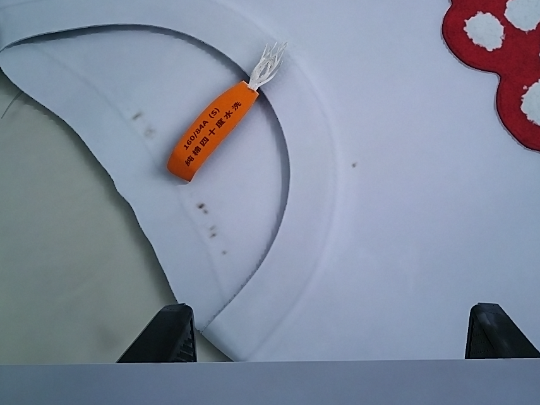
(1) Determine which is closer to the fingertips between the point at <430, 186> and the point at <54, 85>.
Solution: the point at <430, 186>
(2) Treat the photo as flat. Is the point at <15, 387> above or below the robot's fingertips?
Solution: below
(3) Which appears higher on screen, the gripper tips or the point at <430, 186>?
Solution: the point at <430, 186>
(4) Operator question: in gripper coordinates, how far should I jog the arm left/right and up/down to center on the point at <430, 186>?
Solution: 44 mm to the right, then 35 mm down
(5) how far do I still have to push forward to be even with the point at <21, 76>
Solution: around 186 mm
